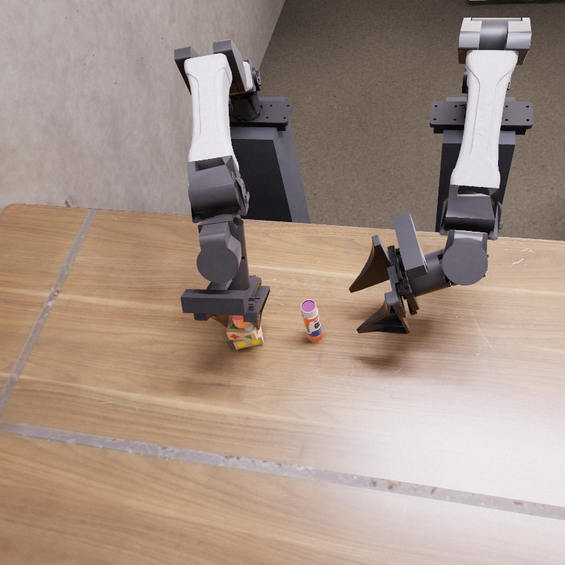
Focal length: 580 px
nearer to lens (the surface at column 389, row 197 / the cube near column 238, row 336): the cube near column 238, row 336
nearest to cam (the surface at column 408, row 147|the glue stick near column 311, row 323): the glue stick near column 311, row 323
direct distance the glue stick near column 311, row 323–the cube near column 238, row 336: 0.4 feet
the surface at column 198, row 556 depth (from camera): 2.7 feet
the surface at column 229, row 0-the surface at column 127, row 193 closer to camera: the surface at column 127, row 193
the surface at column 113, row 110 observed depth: 5.5 feet
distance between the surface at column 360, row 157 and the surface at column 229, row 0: 2.8 feet
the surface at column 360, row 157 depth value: 7.9 feet
